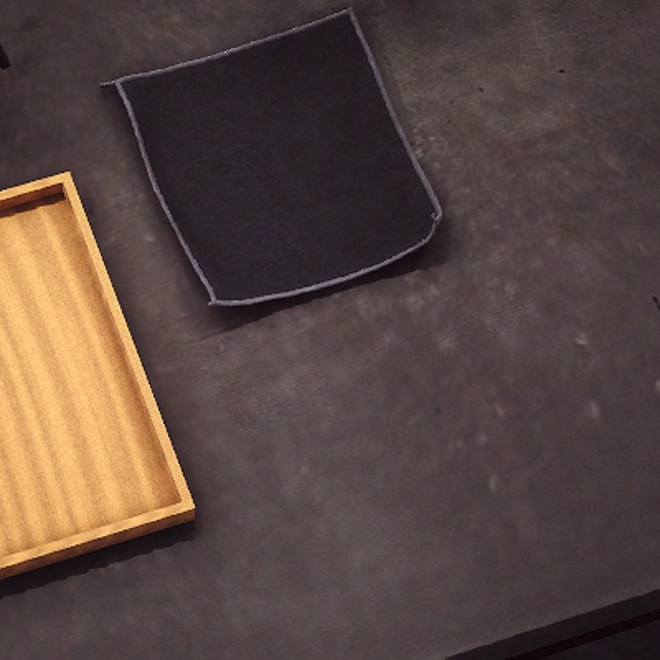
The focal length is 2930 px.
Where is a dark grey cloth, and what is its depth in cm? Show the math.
Location: (274, 198)
Edge pixels: (163, 209), (392, 108)
Span in pixels = √((392 − 163)² + (209 − 108)²) = 250 px
Actual span ≈ 22.2 cm
Depth = focal length × actual span ÷ span in pixels = 2930 × 22.2 ÷ 250 = 260.2 cm
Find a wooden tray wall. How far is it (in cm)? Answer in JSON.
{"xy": [183, 492], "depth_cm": 233.5}
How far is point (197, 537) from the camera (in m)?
2.346
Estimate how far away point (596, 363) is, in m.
2.418
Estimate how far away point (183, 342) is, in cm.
241.9
